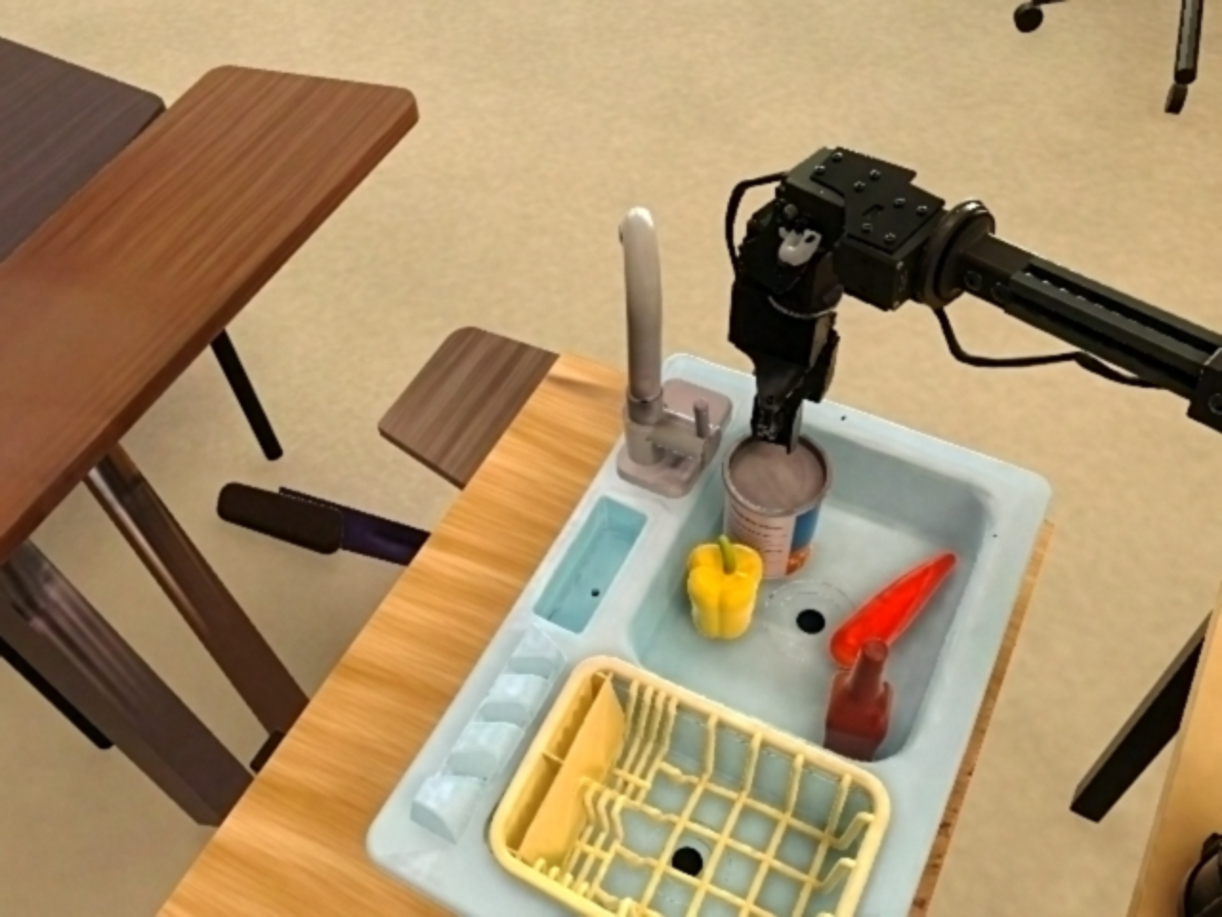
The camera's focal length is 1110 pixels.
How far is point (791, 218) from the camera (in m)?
0.53
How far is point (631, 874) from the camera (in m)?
0.61
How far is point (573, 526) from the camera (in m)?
0.69
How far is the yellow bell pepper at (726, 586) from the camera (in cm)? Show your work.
Actual size: about 4.2 cm
Edge pixels: (687, 586), (758, 586)
Size in the image = 758 - 687 = 71 px
Depth = focal length * actual size / size in the image = 1110 * 4.2 / 71 = 65.7 cm
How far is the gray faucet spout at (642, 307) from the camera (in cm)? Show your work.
Actual size: about 12.9 cm
Edge pixels: (638, 208), (647, 425)
Size in the image = sqrt((647 - 638)^2 + (425 - 208)^2) = 217 px
Depth = focal length * actual size / size in the image = 1110 * 12.9 / 217 = 66.0 cm
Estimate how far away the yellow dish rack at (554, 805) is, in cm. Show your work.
Actual size: about 18.1 cm
Edge pixels: (527, 754), (857, 903)
Size in the image = sqrt((857 - 527)^2 + (903 - 754)^2) = 362 px
Depth = focal length * actual size / size in the image = 1110 * 18.1 / 362 = 55.5 cm
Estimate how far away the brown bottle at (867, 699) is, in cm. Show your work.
Actual size: about 3.3 cm
Edge pixels: (830, 692), (891, 704)
Size in the image = sqrt((891 - 830)^2 + (704 - 692)^2) = 62 px
Depth = focal length * actual size / size in the image = 1110 * 3.3 / 62 = 59.1 cm
